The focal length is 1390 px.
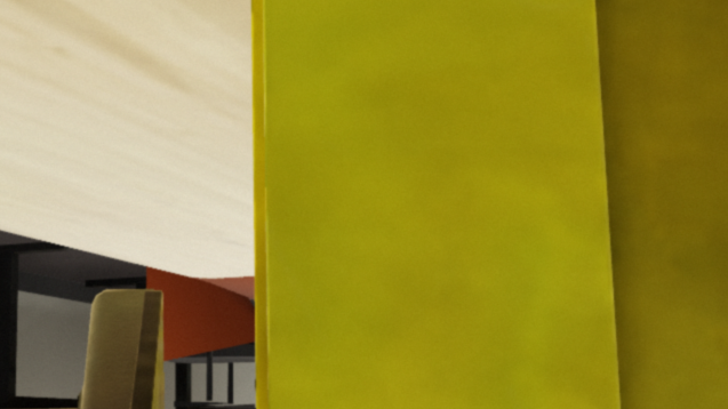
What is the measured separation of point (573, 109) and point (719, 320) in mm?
28

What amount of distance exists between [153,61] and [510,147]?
10.9 centimetres

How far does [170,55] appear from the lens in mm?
244

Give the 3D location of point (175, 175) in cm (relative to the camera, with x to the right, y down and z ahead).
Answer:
(-4.8, -0.7, 35.4)

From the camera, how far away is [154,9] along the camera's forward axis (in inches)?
8.57

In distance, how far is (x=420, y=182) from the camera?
0.153 metres

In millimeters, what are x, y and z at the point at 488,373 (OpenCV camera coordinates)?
(13, 18, 150)

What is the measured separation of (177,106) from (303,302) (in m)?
0.140

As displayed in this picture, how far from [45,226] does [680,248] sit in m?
0.307

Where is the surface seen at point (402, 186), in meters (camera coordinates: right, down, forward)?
(0.004, -0.002, 0.152)

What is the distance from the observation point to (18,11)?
0.217 metres

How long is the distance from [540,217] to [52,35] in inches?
4.29

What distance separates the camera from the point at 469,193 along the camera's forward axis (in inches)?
6.02

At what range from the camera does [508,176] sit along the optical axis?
0.505 ft

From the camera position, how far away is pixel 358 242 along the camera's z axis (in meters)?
0.151

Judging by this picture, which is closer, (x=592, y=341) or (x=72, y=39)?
(x=592, y=341)

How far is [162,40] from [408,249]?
0.321 ft

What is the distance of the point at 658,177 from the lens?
158mm

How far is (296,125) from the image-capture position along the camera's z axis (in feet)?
0.499

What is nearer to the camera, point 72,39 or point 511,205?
point 511,205
